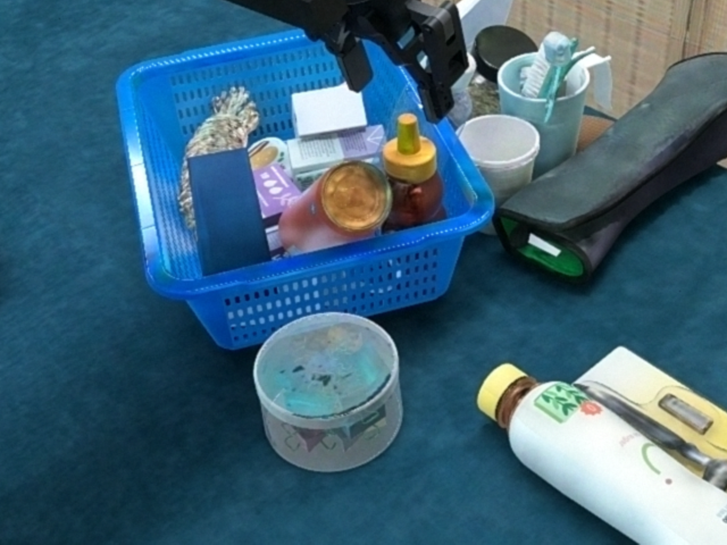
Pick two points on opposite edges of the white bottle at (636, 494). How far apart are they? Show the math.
Physical size ≈ 5.7 cm
Edges: (615, 527), (665, 453)
Size in pixels = sqrt((665 - 615)^2 + (527 - 453)^2) = 89 px
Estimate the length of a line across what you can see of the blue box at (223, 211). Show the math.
Physical size ≈ 5.3 cm
Edges: (194, 217), (260, 204)
Size in pixels = sqrt((260 - 194)^2 + (217 - 204)^2) = 67 px
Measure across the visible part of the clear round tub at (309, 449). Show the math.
Physical size ≈ 9.6 cm
Edges: (269, 441), (402, 419)
Size in pixels = sqrt((402 - 269)^2 + (441 - 419)^2) = 135 px
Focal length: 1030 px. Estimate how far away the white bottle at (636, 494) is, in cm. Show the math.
Depth = focal length * physical size / size in pixels = 1030 * 5.7 / 89 = 66.0 cm
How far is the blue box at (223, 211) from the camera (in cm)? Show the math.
Depth = focal length * physical size / size in pixels = 1030 * 5.3 / 67 = 81.5 cm
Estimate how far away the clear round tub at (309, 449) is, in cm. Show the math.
Depth = focal length * physical size / size in pixels = 1030 * 9.6 / 135 = 73.2 cm
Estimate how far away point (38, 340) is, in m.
0.852
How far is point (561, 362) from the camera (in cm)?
79.6
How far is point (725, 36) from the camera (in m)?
1.575
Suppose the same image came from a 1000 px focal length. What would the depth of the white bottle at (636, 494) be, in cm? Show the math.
Depth = focal length * physical size / size in pixels = 1000 * 5.7 / 89 = 64.0 cm
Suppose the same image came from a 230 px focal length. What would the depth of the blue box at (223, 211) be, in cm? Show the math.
Depth = focal length * physical size / size in pixels = 230 * 5.3 / 67 = 18.2 cm
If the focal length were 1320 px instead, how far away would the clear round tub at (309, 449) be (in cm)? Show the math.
Depth = focal length * physical size / size in pixels = 1320 * 9.6 / 135 = 93.9 cm
